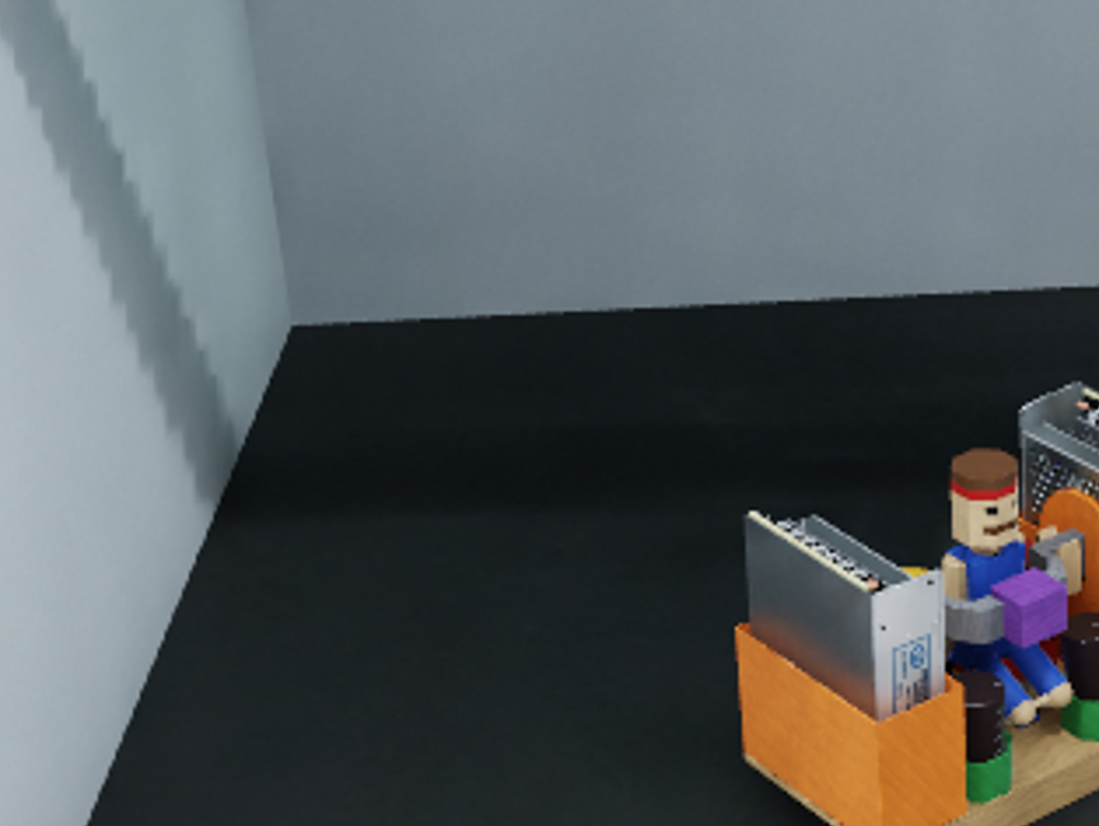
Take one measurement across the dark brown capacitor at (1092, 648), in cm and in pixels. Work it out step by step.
Physical size ≈ 4.3 cm
Endpoints: (1088, 612), (1098, 703)
Size in pixels = √((1098 - 1088)² + (703 - 612)²) = 92 px
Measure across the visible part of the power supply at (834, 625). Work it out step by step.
Physical size ≈ 6.3 cm
Endpoints: (812, 677), (869, 549)
Size in pixels = √((869 - 812)² + (677 - 549)²) = 140 px
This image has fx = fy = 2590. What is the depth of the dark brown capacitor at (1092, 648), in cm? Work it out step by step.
Distance from the camera = focal length × physical size / size in pixels = 2590 × 4.3 / 92 = 121.1 cm
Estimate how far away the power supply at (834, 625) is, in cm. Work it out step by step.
Distance from the camera = focal length × physical size / size in pixels = 2590 × 6.3 / 140 = 116.5 cm
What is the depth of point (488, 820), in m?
1.238
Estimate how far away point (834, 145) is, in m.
1.737
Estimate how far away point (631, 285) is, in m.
1.774
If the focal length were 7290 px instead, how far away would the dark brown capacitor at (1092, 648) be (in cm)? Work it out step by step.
Distance from the camera = focal length × physical size / size in pixels = 7290 × 4.3 / 92 = 340.7 cm
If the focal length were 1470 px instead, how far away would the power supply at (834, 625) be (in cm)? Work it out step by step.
Distance from the camera = focal length × physical size / size in pixels = 1470 × 6.3 / 140 = 66.2 cm
